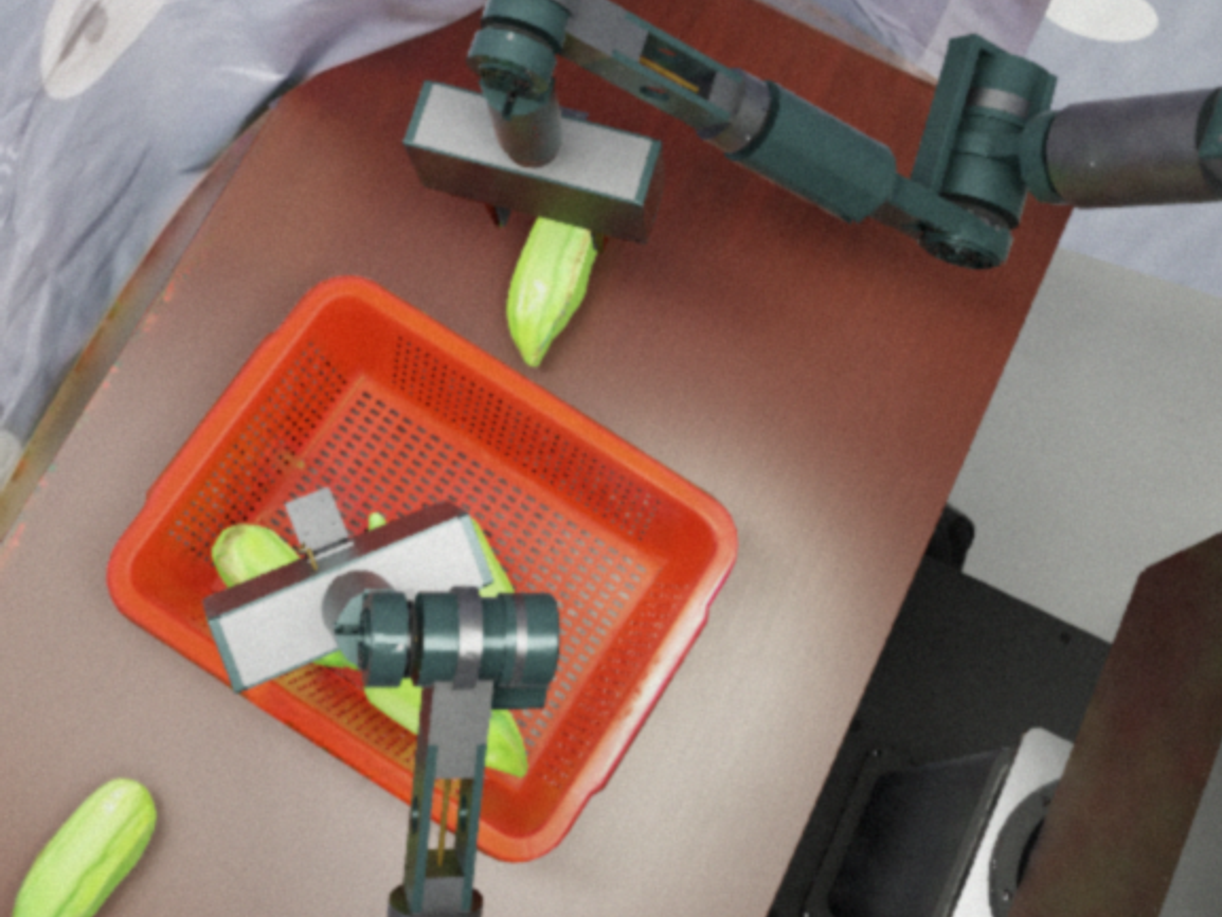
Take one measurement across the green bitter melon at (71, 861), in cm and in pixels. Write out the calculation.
Physical size ≈ 5.1 cm
Edges: (48, 842), (109, 892)
Size in pixels = √((109 − 48)² + (892 − 842)²) = 79 px
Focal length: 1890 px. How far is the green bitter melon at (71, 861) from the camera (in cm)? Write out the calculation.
Distance from the camera = focal length × physical size / size in pixels = 1890 × 5.1 / 79 = 122.0 cm
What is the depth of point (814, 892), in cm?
174.1
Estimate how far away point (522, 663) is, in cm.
93.0
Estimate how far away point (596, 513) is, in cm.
135.4
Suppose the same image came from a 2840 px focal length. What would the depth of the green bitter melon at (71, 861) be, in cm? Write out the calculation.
Distance from the camera = focal length × physical size / size in pixels = 2840 × 5.1 / 79 = 183.3 cm
